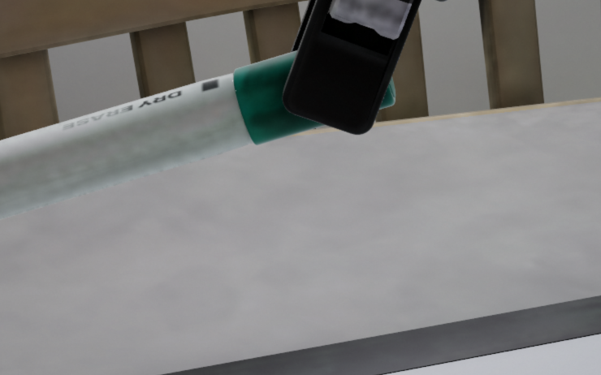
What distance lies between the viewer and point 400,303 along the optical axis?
26.20 inches

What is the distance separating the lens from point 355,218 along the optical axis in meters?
0.733

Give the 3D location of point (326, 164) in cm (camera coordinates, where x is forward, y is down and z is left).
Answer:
(78.4, -0.9, -1.0)

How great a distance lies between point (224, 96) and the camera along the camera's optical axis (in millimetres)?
448

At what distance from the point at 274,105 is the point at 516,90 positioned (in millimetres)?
502

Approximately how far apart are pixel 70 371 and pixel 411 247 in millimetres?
152

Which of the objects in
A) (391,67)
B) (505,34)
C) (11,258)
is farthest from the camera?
(505,34)

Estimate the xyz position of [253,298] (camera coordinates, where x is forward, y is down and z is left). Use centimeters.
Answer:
(66.8, 3.8, 1.6)

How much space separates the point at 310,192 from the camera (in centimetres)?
75.6

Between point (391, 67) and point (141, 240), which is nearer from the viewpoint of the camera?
point (391, 67)

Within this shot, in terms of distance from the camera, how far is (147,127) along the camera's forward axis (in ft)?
1.476

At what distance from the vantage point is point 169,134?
449 mm

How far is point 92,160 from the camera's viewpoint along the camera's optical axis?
1.483 feet

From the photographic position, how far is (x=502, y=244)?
0.712 metres

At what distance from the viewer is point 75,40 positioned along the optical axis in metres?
0.819

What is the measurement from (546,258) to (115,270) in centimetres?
15.7

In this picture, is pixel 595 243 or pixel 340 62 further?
pixel 595 243

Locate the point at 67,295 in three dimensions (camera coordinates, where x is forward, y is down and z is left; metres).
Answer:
(0.668, 0.038, 0.081)

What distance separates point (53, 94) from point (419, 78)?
7.42 inches

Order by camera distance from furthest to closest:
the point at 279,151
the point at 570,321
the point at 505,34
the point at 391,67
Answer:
the point at 505,34
the point at 279,151
the point at 570,321
the point at 391,67

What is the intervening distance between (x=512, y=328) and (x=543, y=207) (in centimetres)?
14.2

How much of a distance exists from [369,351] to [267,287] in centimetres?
8.9

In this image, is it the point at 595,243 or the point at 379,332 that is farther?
the point at 595,243
